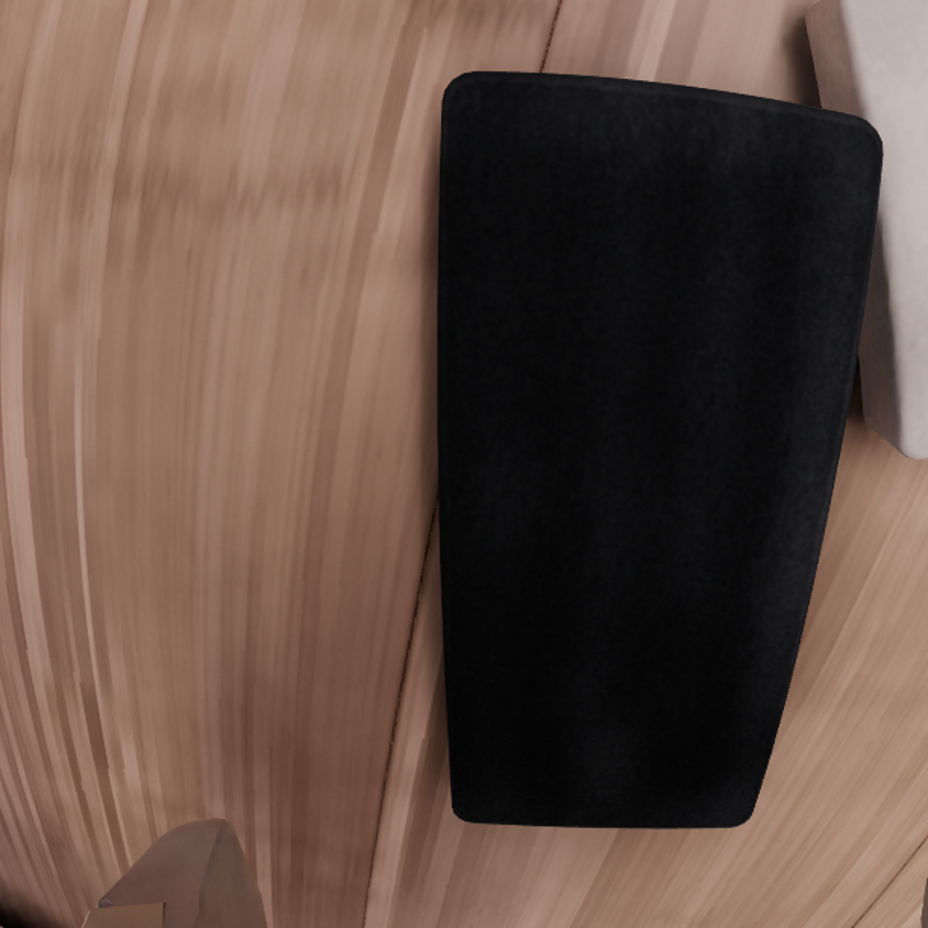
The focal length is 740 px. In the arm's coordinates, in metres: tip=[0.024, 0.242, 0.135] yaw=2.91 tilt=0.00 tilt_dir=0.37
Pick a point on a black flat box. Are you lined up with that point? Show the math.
Black flat box: pixel (576, 235)
Where the gripper would land: (592, 675)
Gap right in the image ≈ -0.004 m
Gap up in the image ≈ 0.069 m
Image right, in the arm's axes = (cos(yaw), sin(yaw)) = (cos(2.91), sin(2.91)) = (-0.973, 0.230)
Image up, in the arm's axes = (-sin(yaw), cos(yaw)) = (-0.230, -0.973)
Move = gap right × image right + gap up × image up = -0.004 × (-0.973, 0.230) + 0.069 × (-0.230, -0.973) = (-0.012, -0.068) m
Target = tip + move = (0.024, 0.242) + (-0.012, -0.068) = (0.012, 0.174) m
Length of the move = √((-0.012)² + (-0.068)²) = 0.069 m
Lined up (within 0.02 m)? 0.069 ≥ 0.02, so no
